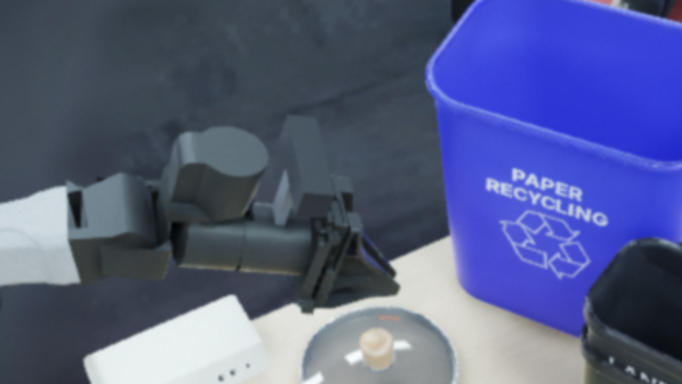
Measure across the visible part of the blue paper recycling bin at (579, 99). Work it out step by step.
True size: about 34.3 cm
Edge pixels: (502, 308), (617, 8)
Apparent size = sqrt((617 - 502)^2 + (308 - 8)^2) = 321 px
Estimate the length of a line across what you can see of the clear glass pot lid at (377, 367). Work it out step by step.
True size: about 16.8 cm
Edge pixels: (300, 371), (457, 363)
Apparent size = sqrt((457 - 300)^2 + (371 - 363)^2) = 157 px
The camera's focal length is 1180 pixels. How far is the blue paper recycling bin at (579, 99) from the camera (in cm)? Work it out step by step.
Depth = focal length * true size / apparent size = 1180 * 34.3 / 321 = 126.1 cm
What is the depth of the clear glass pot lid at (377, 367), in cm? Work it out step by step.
Depth = focal length * true size / apparent size = 1180 * 16.8 / 157 = 126.3 cm
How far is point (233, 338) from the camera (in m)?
1.246
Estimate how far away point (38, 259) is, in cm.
91.5
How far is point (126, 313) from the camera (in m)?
2.322
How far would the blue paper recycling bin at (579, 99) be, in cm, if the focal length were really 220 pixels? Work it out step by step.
Depth = focal length * true size / apparent size = 220 * 34.3 / 321 = 23.5 cm
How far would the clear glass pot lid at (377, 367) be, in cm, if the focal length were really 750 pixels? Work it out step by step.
Depth = focal length * true size / apparent size = 750 * 16.8 / 157 = 80.3 cm
